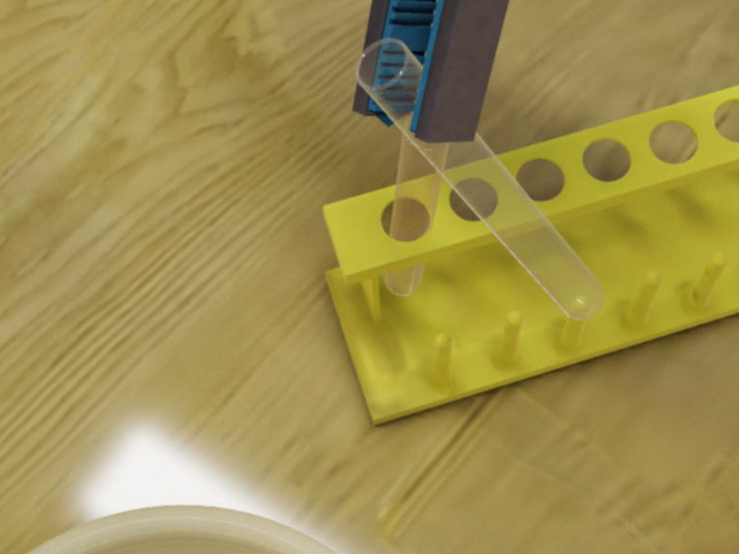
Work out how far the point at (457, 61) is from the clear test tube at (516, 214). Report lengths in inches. 3.3
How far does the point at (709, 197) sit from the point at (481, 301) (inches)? 5.0
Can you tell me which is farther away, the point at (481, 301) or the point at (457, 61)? point at (481, 301)
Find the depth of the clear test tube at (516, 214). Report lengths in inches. 20.4
